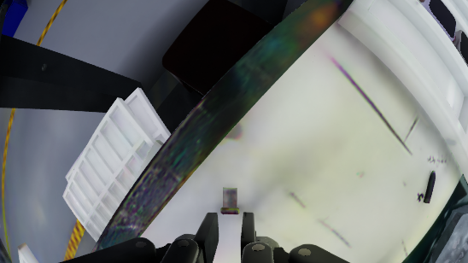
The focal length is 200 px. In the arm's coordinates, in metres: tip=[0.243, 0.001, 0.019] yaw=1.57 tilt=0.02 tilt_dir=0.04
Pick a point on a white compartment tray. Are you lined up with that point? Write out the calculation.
White compartment tray: pixel (453, 104)
Going straight down, the gripper lands at: (233, 213)
Error right in the image ≈ 0.218 m
Error up in the image ≈ 0.091 m
Image right, in the arm's axes = (cos(yaw), sin(yaw)) = (cos(1.57), sin(1.57)) = (0.001, 1.000)
Image up, in the arm's axes = (-sin(yaw), cos(yaw)) = (-1.000, 0.001)
Move = error right * image right + error up * image up = 0.218 * (0.001, 1.000) + 0.091 * (-1.000, 0.001) = (-0.091, 0.218) m
Target = tip + move = (0.243, 0.001) + (-0.091, 0.218) = (0.152, 0.219) m
Distance to move = sqrt((-0.091)^2 + 0.218^2) = 0.236 m
Lined up (within 0.02 m)? 0.236 >= 0.02, so no
